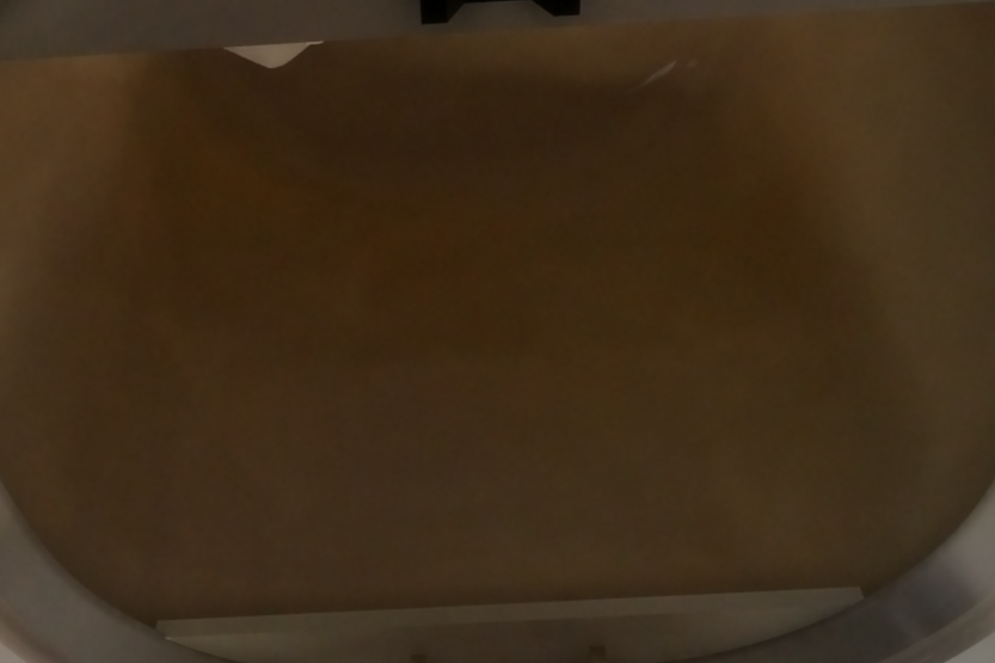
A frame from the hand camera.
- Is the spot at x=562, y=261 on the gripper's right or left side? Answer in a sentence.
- It's right for the spot at x=562, y=261.
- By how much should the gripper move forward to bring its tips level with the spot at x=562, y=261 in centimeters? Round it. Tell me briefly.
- 13 cm or so.
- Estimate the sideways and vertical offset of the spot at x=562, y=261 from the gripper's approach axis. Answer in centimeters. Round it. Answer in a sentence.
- It's 2 cm right and 4 cm down.
